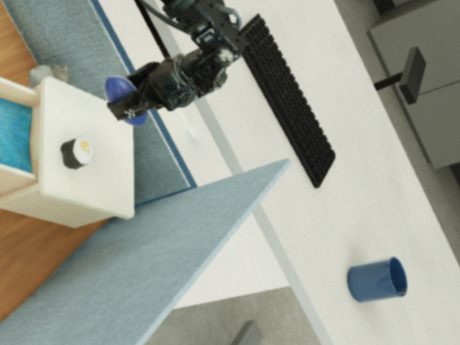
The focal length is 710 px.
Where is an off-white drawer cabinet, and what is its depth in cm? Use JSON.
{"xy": [65, 188], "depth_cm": 84.8}
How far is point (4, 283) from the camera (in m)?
0.871
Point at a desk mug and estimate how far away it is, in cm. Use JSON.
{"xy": [370, 283], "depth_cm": 141.6}
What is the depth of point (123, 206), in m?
0.915
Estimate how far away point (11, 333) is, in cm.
79.4
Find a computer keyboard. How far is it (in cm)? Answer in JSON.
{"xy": [262, 53], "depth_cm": 143.5}
